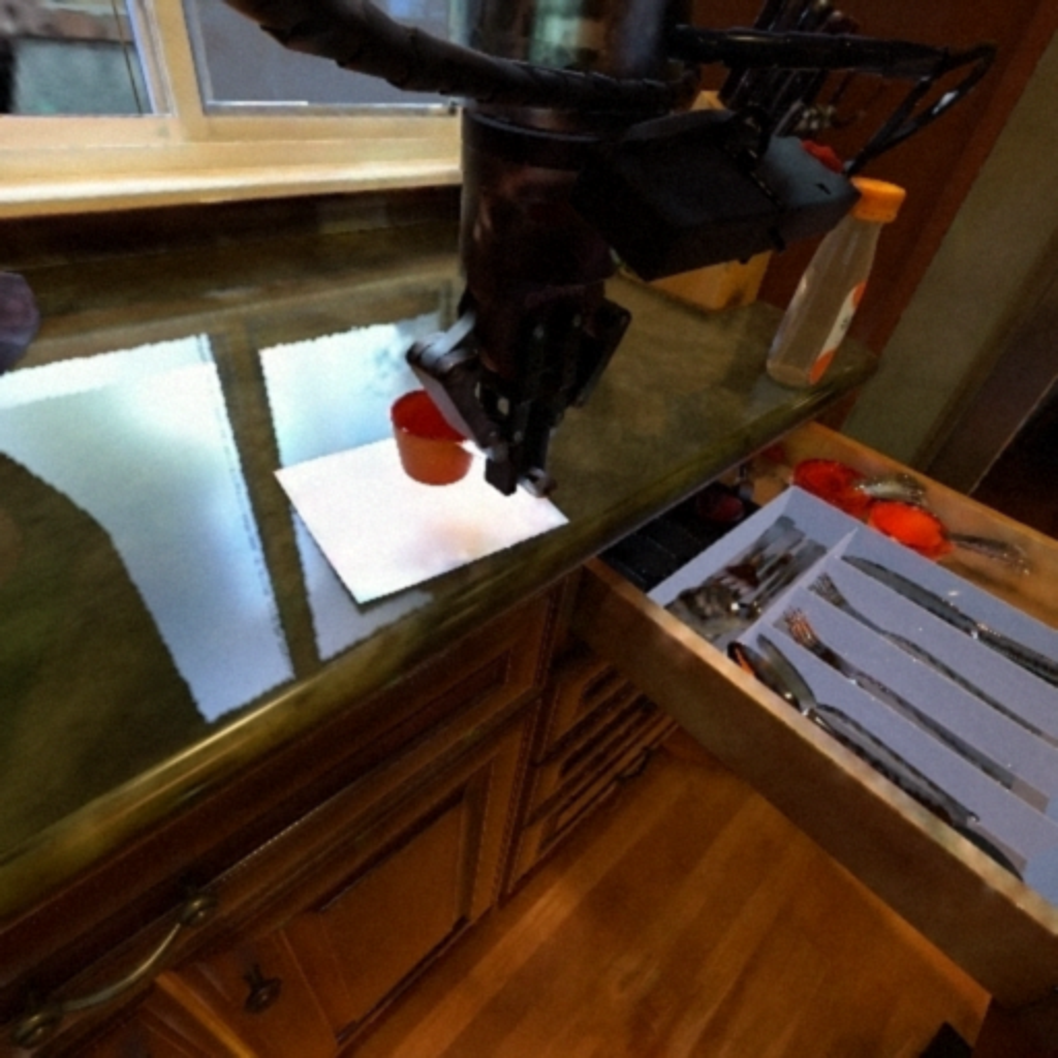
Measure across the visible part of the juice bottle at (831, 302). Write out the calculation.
Actual size ≈ 5.7 cm
Endpoints: (797, 287), (852, 312)
Size in pixels = sqrt((852 - 797)^2 + (312 - 287)^2) = 60 px
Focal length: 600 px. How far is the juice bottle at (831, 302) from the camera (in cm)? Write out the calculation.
Distance = focal length * actual size / size in pixels = 600 * 5.7 / 60 = 57.0 cm
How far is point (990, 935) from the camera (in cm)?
37.4
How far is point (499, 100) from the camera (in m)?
0.142
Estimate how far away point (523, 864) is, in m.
0.913
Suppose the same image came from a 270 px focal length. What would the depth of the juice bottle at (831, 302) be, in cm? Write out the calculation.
Distance = focal length * actual size / size in pixels = 270 * 5.7 / 60 = 25.6 cm
